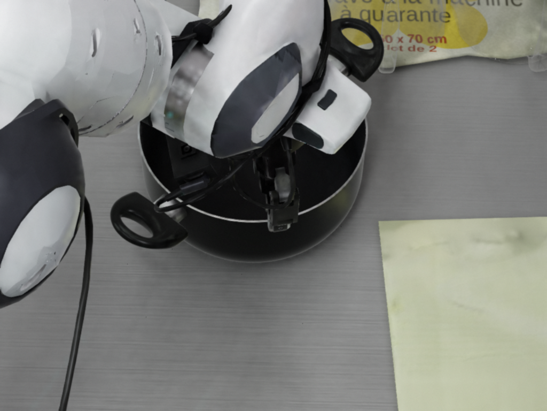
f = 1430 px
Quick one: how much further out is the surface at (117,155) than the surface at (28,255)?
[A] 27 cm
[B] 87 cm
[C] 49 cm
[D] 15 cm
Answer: B
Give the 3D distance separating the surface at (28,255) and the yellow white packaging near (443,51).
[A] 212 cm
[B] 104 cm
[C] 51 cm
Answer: B
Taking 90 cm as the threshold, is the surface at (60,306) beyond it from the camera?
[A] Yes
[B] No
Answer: A
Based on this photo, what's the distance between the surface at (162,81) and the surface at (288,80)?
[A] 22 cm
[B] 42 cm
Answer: A
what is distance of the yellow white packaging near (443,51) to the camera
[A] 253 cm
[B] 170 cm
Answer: B
